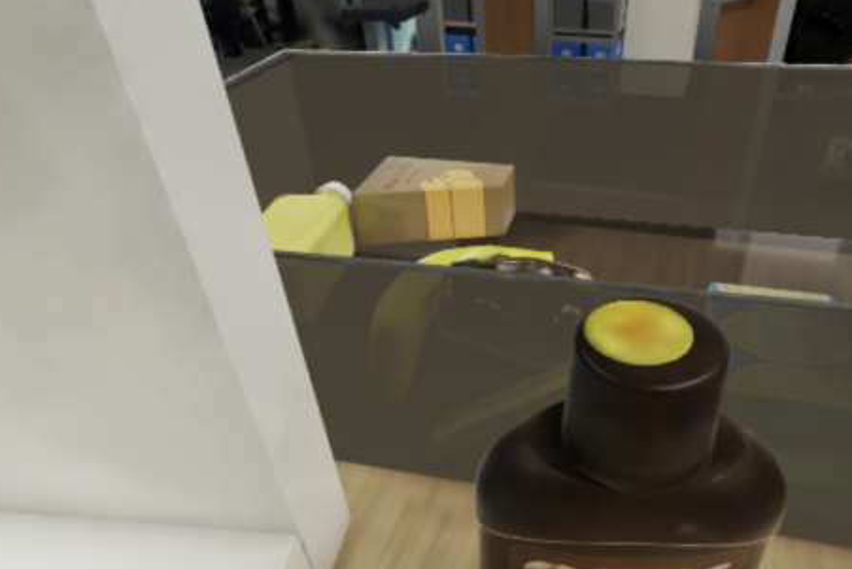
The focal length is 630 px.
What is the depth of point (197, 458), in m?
0.203
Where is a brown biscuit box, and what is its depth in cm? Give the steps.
Location: (380, 218)
Edge pixels: (351, 203), (513, 191)
Span in the image = sqrt((513 - 351)^2 + (203 - 191)^2) = 162 px
Physical span: about 11.7 cm
Depth = focal length * physical span / span in the image = 630 * 11.7 / 162 = 45.5 cm
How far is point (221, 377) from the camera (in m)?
0.178
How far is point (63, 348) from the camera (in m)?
0.177
